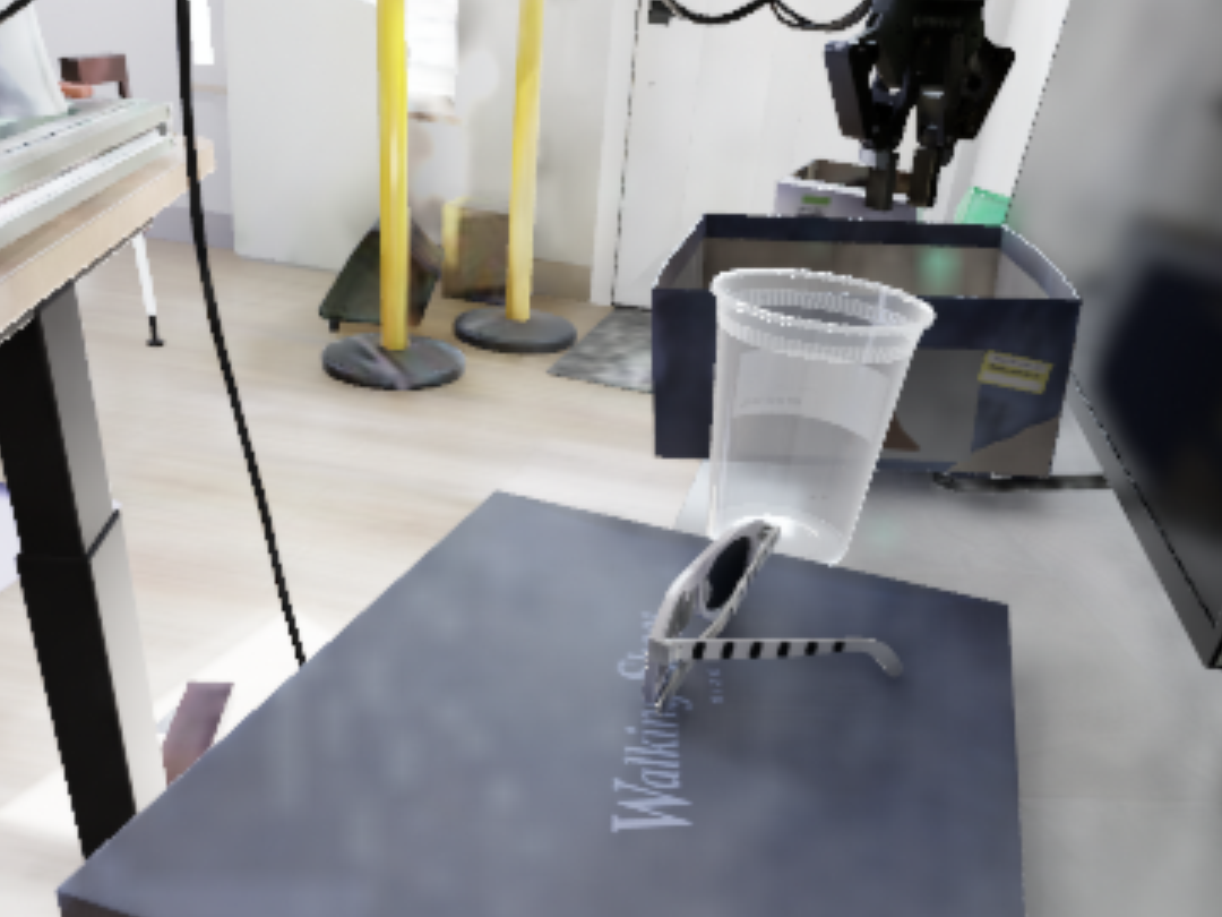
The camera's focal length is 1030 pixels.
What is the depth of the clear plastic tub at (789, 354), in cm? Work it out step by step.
Actual size: about 9.3 cm
Edge pixels: (713, 392), (885, 431)
Size in pixels = sqrt((885 - 713)^2 + (431 - 392)^2) = 176 px
Distance = focal length * actual size / size in pixels = 1030 * 9.3 / 176 = 54.4 cm
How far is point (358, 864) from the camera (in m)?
0.312
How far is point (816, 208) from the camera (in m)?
0.974
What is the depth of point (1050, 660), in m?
0.522
